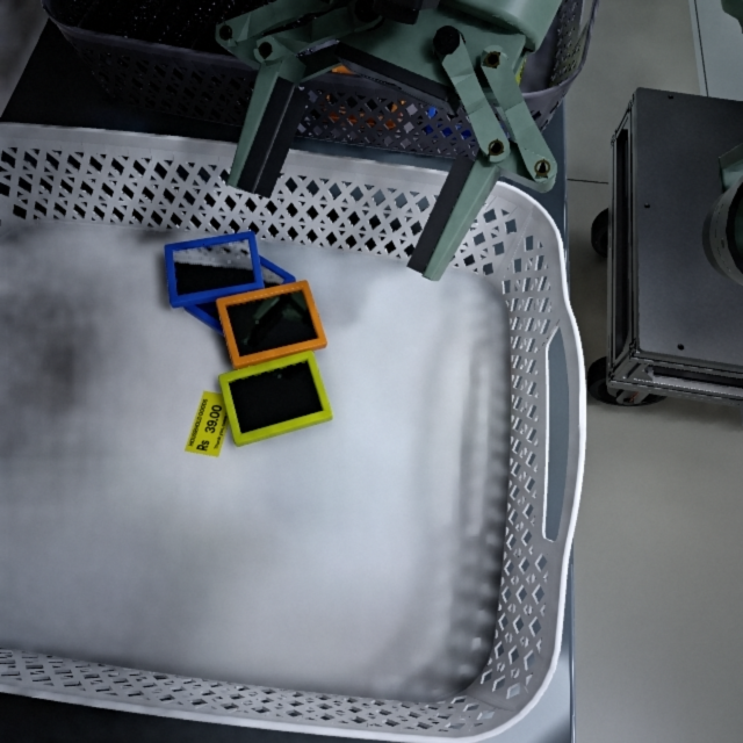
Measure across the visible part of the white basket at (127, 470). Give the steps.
True span: about 27.1 cm
Edges: (252, 727), (305, 150)
Apparent span = sqrt((305 - 252)^2 + (727 - 150)^2) = 579 px
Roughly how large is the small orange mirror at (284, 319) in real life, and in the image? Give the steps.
True span: about 5.3 cm
Edges: (224, 334), (318, 312)
Apparent span = sqrt((318 - 224)^2 + (334 - 312)^2) = 97 px
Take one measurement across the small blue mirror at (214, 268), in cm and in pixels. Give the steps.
True span: about 5.2 cm
Edges: (167, 276), (259, 261)
Apparent span = sqrt((259 - 167)^2 + (276 - 261)^2) = 93 px
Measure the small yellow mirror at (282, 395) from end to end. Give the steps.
True span: about 5.2 cm
Edges: (226, 411), (322, 384)
Apparent span = sqrt((322 - 226)^2 + (411 - 384)^2) = 100 px
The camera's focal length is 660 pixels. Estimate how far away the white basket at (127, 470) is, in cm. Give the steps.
Distance = focal length * true span / apparent span = 660 * 27.1 / 579 = 30.9 cm
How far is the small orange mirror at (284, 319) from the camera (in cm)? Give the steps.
Distance = focal length * true span / apparent span = 660 * 5.3 / 97 = 36.1 cm
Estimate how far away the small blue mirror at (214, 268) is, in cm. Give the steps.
Distance = focal length * true span / apparent span = 660 * 5.2 / 93 = 36.9 cm
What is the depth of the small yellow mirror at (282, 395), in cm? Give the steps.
Distance = focal length * true span / apparent span = 660 * 5.2 / 100 = 34.3 cm
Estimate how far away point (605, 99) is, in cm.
166.5
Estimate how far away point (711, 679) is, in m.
1.117
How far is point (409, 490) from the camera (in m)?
0.335
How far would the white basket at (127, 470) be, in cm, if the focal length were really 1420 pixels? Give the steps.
Distance = focal length * true span / apparent span = 1420 * 27.1 / 579 = 66.5 cm
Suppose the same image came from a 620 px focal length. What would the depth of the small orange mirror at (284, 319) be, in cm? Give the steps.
Distance = focal length * true span / apparent span = 620 * 5.3 / 97 = 33.9 cm
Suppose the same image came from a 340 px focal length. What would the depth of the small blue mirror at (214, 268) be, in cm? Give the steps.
Distance = focal length * true span / apparent span = 340 * 5.2 / 93 = 19.0 cm
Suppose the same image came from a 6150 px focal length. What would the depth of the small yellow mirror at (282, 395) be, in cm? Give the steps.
Distance = focal length * true span / apparent span = 6150 * 5.2 / 100 = 319.8 cm
